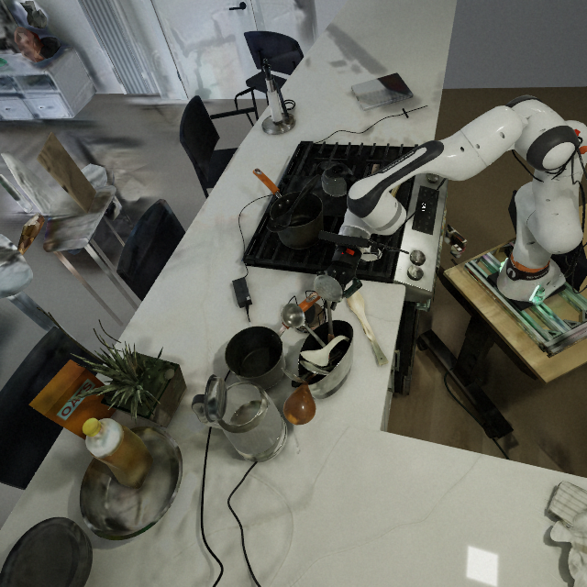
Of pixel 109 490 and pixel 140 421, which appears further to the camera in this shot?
pixel 140 421

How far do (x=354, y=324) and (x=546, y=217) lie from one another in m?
0.61

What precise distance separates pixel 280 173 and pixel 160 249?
2.122 ft

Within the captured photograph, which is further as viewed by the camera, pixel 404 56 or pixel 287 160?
pixel 404 56

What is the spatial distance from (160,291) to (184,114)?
1.17m

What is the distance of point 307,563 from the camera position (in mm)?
951

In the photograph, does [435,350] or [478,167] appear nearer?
[478,167]

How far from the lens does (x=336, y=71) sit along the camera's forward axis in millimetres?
2396

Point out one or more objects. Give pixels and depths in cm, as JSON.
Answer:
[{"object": "oil bottle", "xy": [105, 448], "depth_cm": 97.6}, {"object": "white spoon", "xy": [315, 359], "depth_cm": 112.4}, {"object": "glass pitcher", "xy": [239, 415], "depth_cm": 114.2}, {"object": "small pot", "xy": [250, 352], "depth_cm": 131.6}, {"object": "potted plant", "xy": [160, 386], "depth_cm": 113.2}, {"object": "steel skimmer", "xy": [328, 288], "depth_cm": 107.4}]

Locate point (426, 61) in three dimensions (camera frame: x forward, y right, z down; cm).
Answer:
(228.3, 73.1, -127.7)

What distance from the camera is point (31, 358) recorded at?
140.1 cm

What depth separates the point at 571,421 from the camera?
188.8 centimetres

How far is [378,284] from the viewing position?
140.4 cm

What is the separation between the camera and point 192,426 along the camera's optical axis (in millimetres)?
1205

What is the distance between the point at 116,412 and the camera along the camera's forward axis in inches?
50.21

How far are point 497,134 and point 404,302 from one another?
67.4cm

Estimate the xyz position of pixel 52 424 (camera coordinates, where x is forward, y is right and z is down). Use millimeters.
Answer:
(1485, -863, 469)

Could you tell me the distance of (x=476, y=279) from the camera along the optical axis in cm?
157.6
